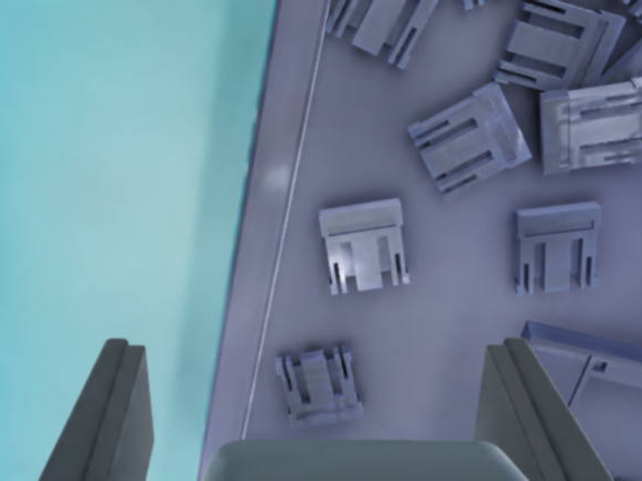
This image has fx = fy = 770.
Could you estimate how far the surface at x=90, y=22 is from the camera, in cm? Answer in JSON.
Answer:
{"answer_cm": 16.7}
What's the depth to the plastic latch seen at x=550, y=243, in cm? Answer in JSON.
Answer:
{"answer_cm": 17.7}
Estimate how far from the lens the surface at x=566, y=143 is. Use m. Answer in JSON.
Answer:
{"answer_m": 0.166}
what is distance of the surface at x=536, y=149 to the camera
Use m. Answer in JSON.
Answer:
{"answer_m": 0.172}
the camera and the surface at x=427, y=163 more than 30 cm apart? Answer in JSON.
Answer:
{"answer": false}
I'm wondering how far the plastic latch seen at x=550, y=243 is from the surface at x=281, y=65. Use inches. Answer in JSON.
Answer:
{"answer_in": 2.9}
